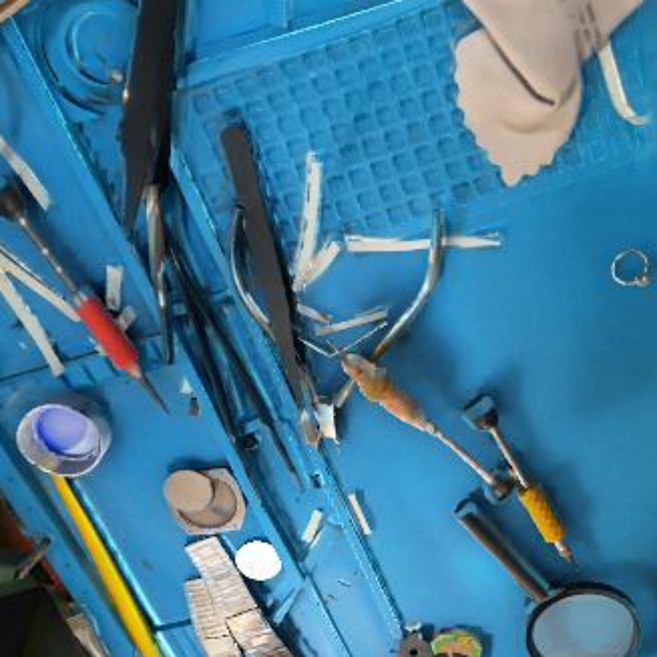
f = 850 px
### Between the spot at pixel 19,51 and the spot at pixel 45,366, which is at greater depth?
spot at pixel 45,366

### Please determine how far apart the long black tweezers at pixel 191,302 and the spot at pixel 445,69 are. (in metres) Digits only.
0.118

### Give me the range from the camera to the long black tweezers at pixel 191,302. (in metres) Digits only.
0.310

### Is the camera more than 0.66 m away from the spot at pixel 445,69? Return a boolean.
false

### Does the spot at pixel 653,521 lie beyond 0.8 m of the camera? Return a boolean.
false

